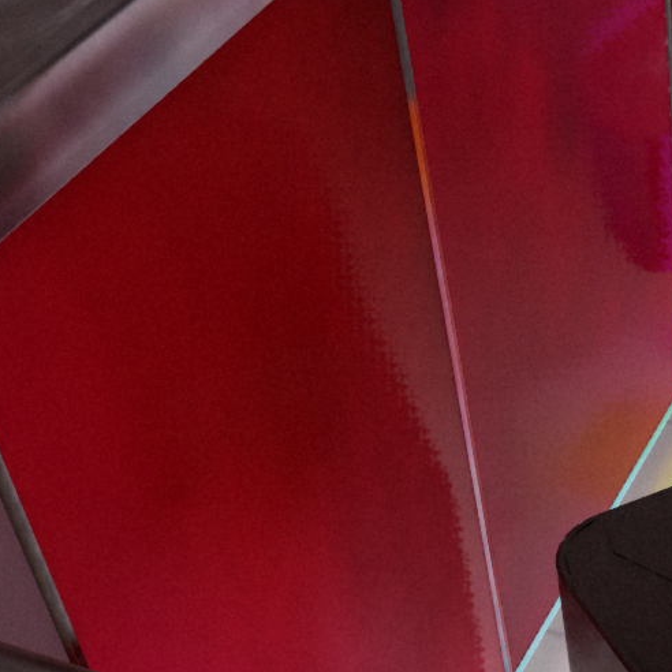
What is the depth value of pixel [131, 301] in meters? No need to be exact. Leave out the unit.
0.66
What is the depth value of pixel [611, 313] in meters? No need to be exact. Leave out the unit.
1.18
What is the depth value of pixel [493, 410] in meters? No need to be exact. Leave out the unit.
1.02
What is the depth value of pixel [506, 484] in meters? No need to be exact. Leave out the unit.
1.05
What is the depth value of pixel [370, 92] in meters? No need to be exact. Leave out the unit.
0.81
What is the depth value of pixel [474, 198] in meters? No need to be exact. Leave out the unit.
0.94
